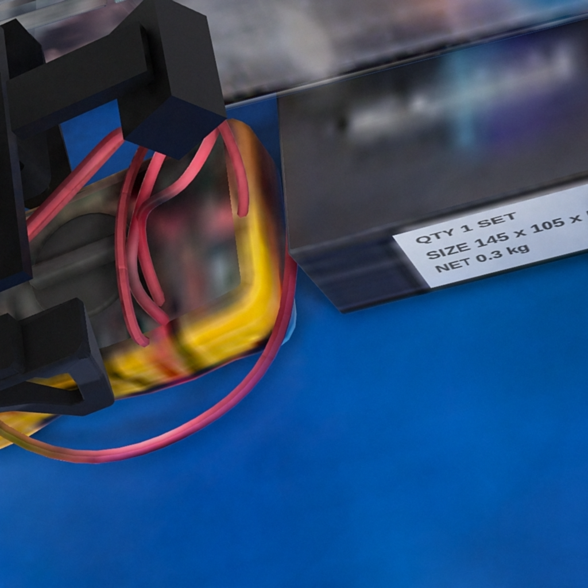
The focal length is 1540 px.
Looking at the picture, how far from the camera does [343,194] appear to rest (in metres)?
0.53

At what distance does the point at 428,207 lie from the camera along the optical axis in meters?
0.51

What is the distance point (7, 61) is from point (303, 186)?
0.358 ft

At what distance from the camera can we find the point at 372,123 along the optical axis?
53.5 cm

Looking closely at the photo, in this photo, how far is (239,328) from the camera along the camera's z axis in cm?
54.4

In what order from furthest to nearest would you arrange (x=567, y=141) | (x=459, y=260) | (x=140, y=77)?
(x=459, y=260) > (x=567, y=141) > (x=140, y=77)

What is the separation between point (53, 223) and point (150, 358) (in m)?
0.08

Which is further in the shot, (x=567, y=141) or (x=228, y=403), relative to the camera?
(x=228, y=403)

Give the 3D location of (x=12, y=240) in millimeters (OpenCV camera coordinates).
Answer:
(-87, -16, 478)

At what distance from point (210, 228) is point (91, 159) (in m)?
0.05

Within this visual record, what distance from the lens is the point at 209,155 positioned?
0.57 meters

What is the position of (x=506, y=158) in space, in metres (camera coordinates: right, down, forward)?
(0.070, -0.045, 0.507)

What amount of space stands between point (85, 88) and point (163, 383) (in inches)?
5.20

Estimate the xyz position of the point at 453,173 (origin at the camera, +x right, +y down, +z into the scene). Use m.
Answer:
(0.053, -0.040, 0.513)

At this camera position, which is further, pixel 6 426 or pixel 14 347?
pixel 6 426

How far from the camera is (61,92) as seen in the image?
1.562ft

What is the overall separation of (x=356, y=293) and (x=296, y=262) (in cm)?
3.2

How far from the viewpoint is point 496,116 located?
1.692 ft

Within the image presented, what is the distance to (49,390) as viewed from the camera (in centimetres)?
54.6

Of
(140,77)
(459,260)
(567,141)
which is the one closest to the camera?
(140,77)

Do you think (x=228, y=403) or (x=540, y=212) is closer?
(x=540, y=212)

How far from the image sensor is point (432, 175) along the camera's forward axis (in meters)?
0.52

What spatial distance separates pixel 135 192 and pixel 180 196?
0.066 feet
